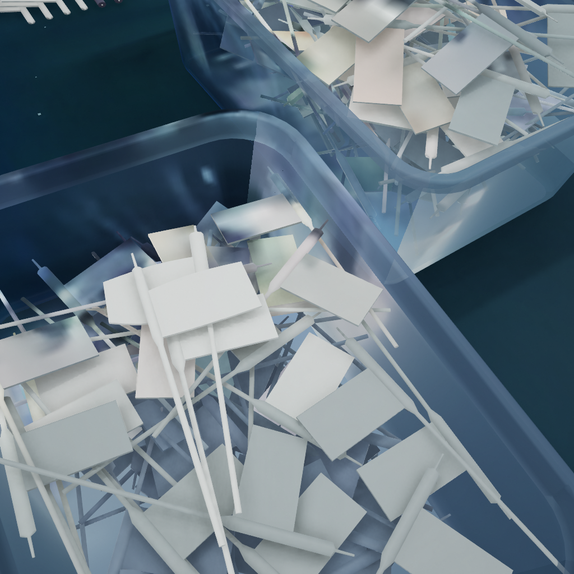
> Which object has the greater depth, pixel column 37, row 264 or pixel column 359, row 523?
pixel column 37, row 264
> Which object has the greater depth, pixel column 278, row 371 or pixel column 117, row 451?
pixel column 278, row 371
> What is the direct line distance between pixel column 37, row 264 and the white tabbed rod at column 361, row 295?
101 millimetres
